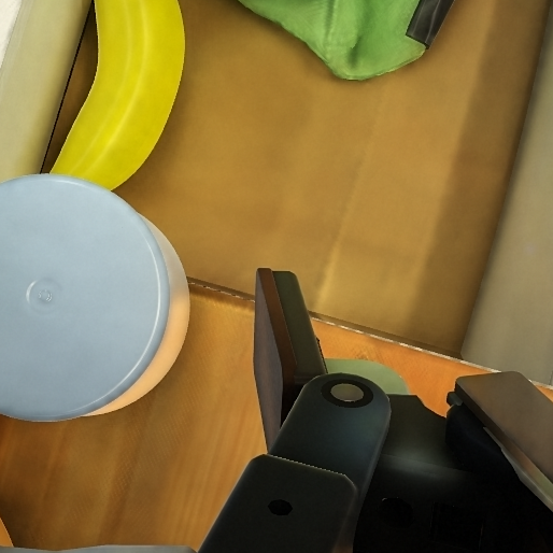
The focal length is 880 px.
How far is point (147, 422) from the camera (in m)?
0.197
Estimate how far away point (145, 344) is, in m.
0.133
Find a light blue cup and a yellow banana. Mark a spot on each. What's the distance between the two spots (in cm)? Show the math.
Light blue cup: at (38, 267), depth ~ 13.4 cm
Yellow banana: at (137, 62), depth ~ 27.7 cm
Offset in the image plane ~ 6.1 cm
Depth offset = 27.7 - 13.4 = 14.3 cm
Total distance = sqrt(offset in the image plane**2 + depth offset**2) = sqrt(6.1**2 + 14.3**2) = 15.5 cm
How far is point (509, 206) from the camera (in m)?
0.277
